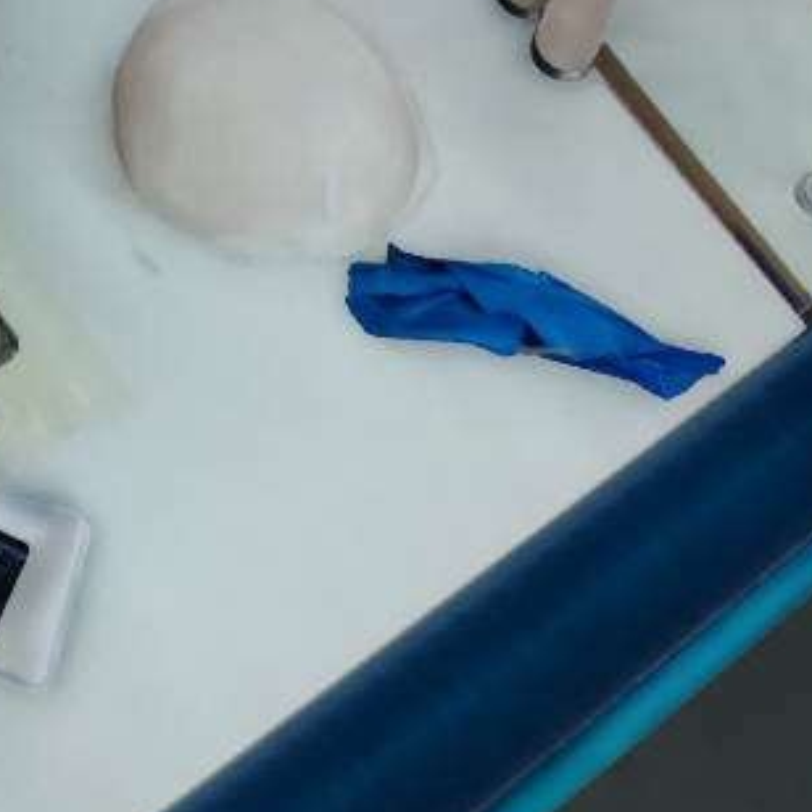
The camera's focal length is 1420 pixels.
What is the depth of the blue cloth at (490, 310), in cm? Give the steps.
Actual span: about 22.1 cm
Edge pixels: (348, 279), (724, 361)
Apparent span = sqrt((724 - 348)^2 + (361 - 279)^2) = 385 px
Distance from the camera = focal length * actual span / apparent span = 1420 * 22.1 / 385 = 81.5 cm
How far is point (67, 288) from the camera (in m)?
0.772
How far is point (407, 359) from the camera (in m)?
0.805
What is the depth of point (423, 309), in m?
0.801
